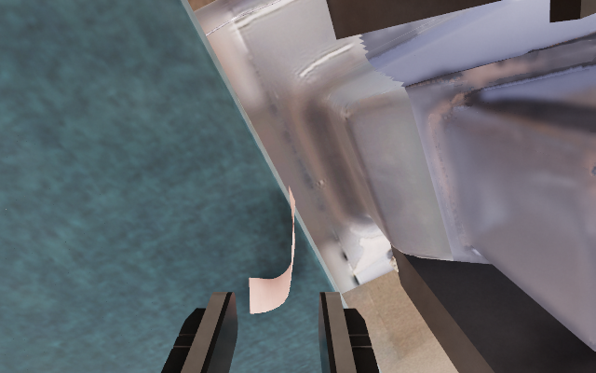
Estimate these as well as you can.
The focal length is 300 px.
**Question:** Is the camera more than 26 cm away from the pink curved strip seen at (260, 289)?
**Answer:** No

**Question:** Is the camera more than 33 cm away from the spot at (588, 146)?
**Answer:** No

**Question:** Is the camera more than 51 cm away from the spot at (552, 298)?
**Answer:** No

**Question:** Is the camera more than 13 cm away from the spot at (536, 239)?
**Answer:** Yes

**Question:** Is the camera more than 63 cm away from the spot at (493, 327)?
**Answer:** No

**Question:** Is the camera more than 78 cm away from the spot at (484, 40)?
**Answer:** No

